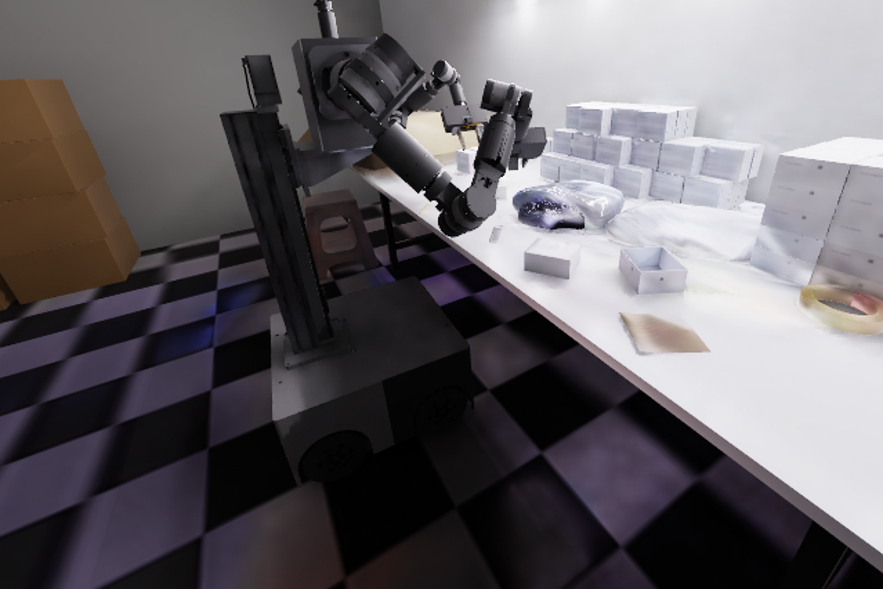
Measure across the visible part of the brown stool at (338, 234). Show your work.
Actual size: about 45.5 cm
Edge pixels: (328, 192), (346, 262)
Size in the image = sqrt((346 - 328)^2 + (262 - 192)^2) = 72 px
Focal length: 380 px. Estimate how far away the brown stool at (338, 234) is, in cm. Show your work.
Depth = focal length * actual size / size in the image = 380 * 45.5 / 72 = 240.1 cm
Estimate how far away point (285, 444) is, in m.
1.027
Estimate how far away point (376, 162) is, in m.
1.663
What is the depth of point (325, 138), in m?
0.928
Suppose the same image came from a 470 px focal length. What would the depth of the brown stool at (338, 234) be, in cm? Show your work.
Depth = focal length * actual size / size in the image = 470 * 45.5 / 72 = 297.0 cm
